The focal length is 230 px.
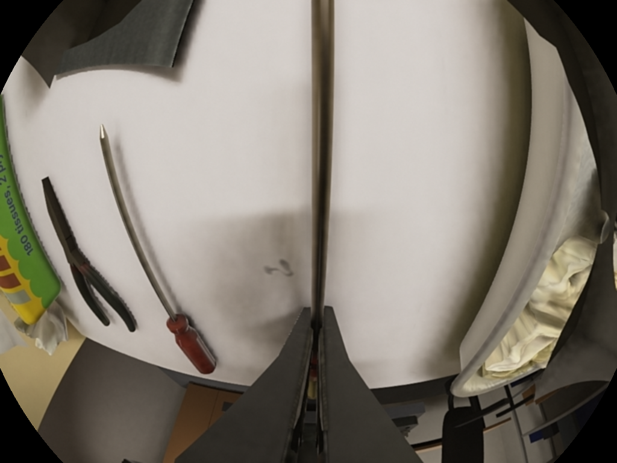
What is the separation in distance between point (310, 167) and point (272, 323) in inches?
3.09

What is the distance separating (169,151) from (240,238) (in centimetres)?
4.0

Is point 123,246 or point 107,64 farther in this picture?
point 123,246

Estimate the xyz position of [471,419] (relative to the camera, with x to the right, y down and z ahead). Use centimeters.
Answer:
(65.8, 76.1, 54.9)

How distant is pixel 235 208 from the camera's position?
0.247 ft

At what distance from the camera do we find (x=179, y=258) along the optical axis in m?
0.090

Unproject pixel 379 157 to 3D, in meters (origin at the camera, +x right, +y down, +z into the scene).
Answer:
(0.021, -0.022, 0.063)

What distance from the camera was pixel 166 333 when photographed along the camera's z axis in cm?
13.1

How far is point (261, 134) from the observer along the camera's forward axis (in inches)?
2.44

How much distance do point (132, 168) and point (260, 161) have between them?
5.3 centimetres

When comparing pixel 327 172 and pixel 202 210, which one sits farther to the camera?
pixel 202 210

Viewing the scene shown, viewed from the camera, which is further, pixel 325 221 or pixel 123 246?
pixel 123 246

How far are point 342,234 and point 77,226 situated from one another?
0.482 ft

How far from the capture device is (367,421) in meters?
0.039

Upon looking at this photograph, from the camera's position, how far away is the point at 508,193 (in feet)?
0.207

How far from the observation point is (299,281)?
9.1 cm

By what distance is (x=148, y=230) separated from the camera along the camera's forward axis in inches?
3.30
